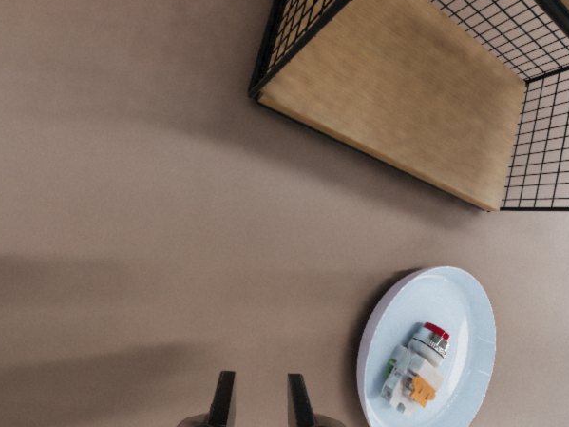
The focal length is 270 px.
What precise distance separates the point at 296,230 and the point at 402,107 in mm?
143

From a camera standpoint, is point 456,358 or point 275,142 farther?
point 456,358

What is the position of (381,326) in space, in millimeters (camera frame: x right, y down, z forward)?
(90, 107, 265)

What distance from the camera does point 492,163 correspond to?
1.009ft

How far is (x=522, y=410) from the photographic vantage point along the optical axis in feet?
1.29

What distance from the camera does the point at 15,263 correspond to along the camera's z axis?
141mm

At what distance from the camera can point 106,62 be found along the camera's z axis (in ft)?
0.52

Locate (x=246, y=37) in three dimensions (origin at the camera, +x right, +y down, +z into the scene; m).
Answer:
(-0.030, -0.132, 0.200)

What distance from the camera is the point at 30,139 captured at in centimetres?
14.2

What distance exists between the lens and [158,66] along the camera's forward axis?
17.3 cm

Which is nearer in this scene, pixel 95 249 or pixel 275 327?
pixel 95 249

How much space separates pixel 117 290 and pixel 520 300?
1.544 ft

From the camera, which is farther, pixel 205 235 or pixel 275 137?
pixel 275 137

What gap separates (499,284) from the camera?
14.16 inches

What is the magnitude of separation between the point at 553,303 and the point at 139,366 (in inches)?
21.20

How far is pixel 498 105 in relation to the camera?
1.014 ft

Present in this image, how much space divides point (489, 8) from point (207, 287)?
0.43 meters
